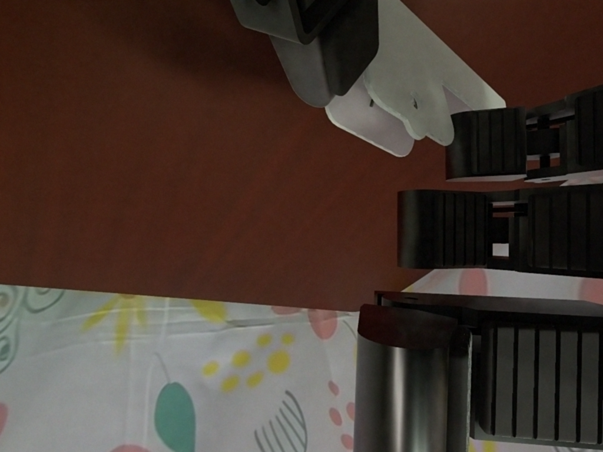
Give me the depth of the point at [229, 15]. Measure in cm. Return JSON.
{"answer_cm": 16.9}
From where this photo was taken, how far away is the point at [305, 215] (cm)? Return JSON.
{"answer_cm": 31.2}
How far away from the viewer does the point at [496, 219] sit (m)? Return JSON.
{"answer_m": 0.104}
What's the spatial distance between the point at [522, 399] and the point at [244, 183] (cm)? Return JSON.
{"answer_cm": 23.0}
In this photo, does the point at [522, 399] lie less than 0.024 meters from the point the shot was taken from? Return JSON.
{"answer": false}
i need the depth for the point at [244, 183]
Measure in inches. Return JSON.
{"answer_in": 10.4}
